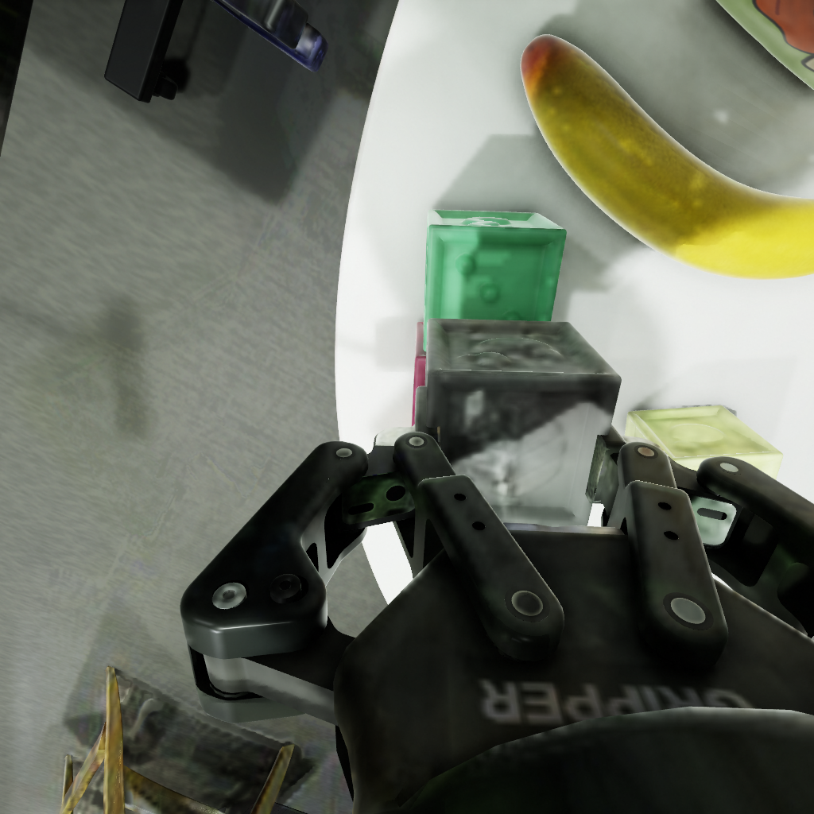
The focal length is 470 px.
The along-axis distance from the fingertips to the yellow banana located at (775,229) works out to six centimetres.
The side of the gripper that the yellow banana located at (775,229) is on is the right.
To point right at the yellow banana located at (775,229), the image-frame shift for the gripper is up.
